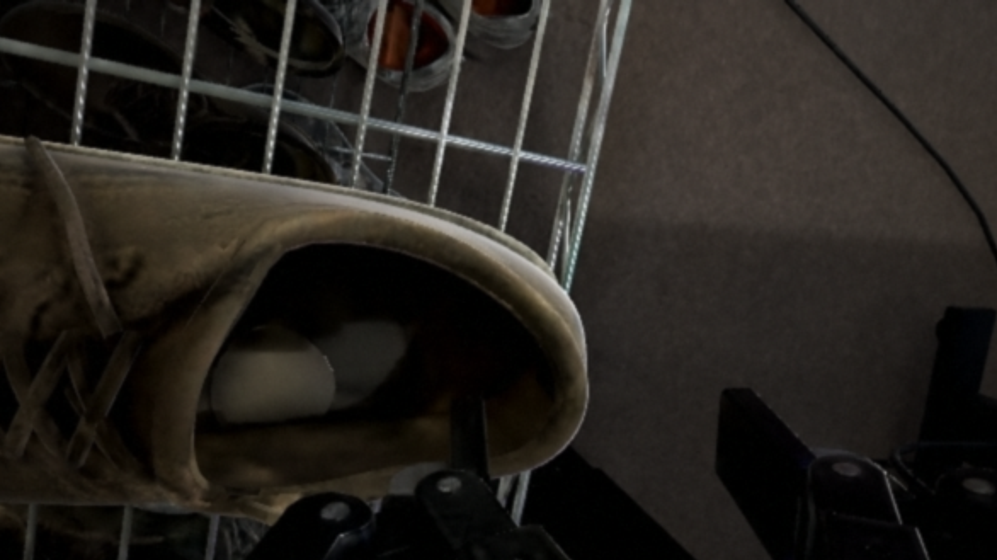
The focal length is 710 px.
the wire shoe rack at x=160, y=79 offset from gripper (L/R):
0.131 m to the left.
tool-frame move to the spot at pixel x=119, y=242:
0.112 m to the left, 0.043 m up, 0.016 m forward.
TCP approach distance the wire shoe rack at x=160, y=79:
0.100 m.
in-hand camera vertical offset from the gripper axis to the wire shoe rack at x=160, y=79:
0.084 m up.
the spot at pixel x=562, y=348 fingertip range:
0.025 m.
